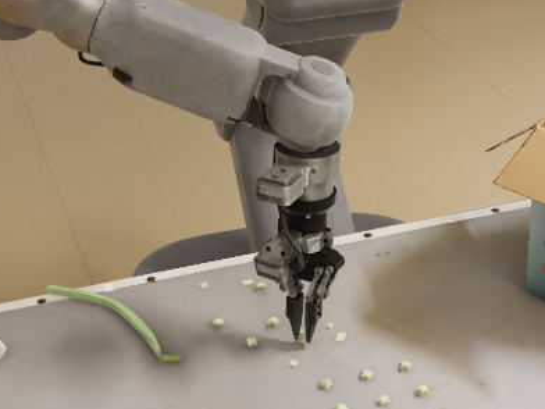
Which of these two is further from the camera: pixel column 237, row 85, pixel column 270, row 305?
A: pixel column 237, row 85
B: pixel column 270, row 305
B
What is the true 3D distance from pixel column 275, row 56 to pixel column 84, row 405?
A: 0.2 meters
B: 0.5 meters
B
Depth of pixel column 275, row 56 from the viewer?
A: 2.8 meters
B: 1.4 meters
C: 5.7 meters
B
